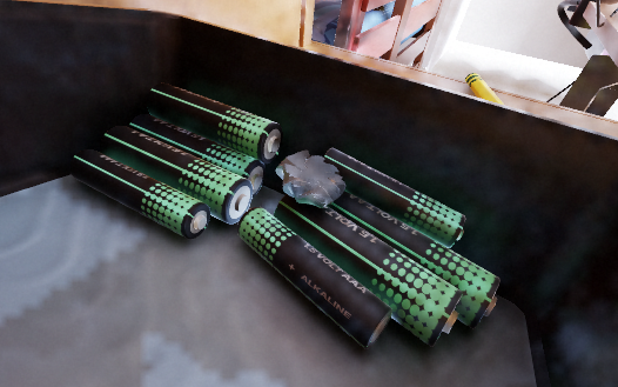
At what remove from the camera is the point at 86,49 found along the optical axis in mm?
101

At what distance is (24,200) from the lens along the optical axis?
8.6 centimetres

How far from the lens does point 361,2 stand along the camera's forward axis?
955 mm

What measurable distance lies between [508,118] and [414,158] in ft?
0.084

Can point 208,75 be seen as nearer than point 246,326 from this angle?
No

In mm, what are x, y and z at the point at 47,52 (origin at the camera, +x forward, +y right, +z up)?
(91, -77, 42)

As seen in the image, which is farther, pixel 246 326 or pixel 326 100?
pixel 326 100

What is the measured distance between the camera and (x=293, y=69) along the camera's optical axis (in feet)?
0.369

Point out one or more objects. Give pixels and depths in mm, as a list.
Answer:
- battery [113, 173]: 91 mm

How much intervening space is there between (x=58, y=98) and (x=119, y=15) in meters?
0.036

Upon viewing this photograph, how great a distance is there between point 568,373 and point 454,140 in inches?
2.34

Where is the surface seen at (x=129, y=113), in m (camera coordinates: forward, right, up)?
(0.119, -0.068, 0.030)

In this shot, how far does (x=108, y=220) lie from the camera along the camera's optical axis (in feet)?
0.287

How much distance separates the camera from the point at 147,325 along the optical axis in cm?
6.6

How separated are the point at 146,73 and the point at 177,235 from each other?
0.234ft

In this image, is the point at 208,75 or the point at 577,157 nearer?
the point at 577,157

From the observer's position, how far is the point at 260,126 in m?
0.106

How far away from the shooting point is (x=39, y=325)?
60 mm
